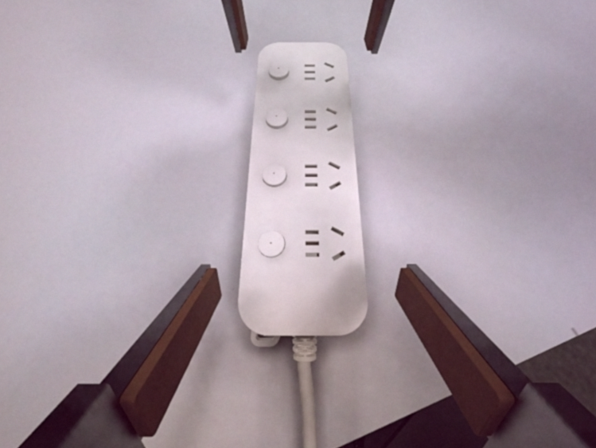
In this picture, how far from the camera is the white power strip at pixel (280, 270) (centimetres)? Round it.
11 cm

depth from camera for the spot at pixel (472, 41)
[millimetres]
207 mm

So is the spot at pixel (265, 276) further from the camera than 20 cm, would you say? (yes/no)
no

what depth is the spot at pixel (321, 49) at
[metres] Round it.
0.16 m

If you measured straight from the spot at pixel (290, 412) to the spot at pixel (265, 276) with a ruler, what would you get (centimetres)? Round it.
8 cm

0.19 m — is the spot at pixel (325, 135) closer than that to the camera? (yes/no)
yes

